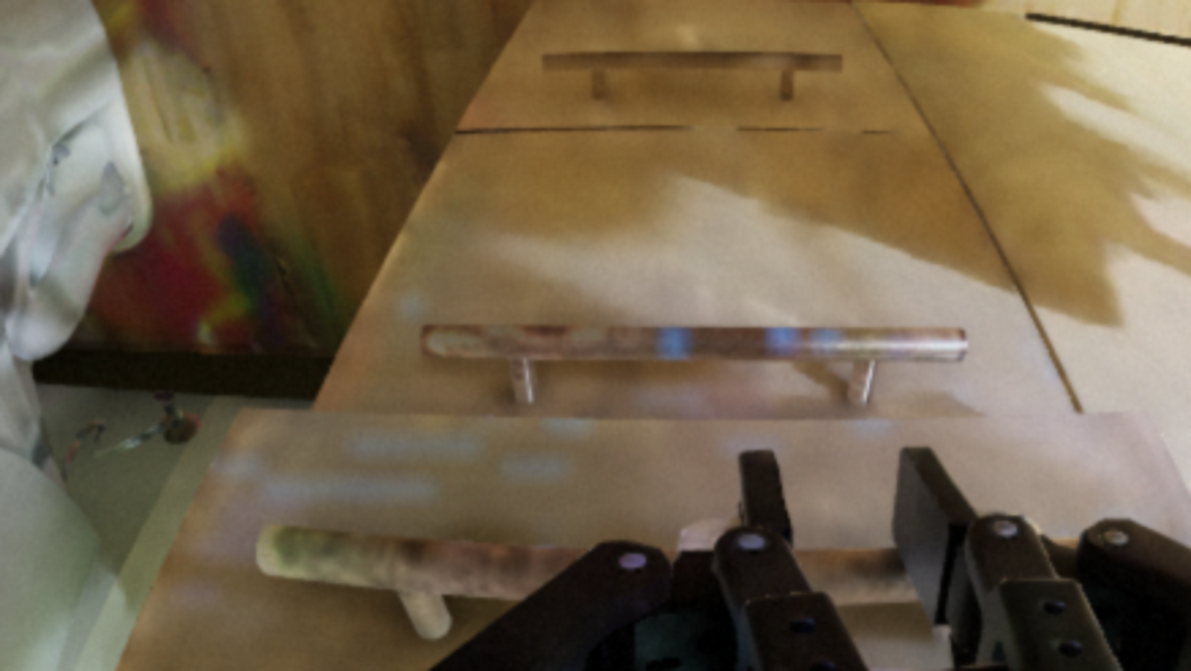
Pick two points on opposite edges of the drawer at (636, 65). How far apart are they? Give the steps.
Physical size: about 29.9 cm
Endpoints: (493, 65), (890, 65)
Size in pixels = 890 - 493 = 397 px
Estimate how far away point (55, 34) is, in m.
0.751
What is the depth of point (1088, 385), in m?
0.294
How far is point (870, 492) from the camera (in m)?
0.211
